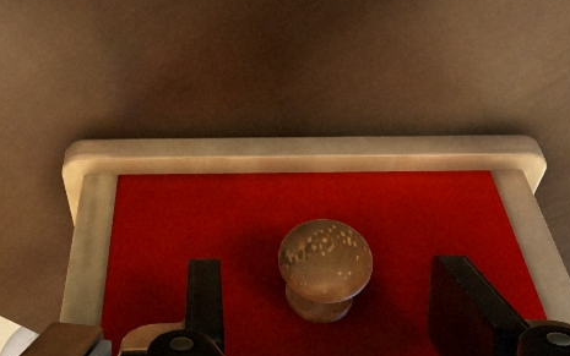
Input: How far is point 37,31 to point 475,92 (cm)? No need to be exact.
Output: About 13 cm.
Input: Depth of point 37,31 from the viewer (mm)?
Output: Roughly 183 mm.
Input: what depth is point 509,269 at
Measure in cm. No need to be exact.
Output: Estimated at 20 cm.
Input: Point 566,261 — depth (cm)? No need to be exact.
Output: About 28 cm.
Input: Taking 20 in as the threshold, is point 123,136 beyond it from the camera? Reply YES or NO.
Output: NO
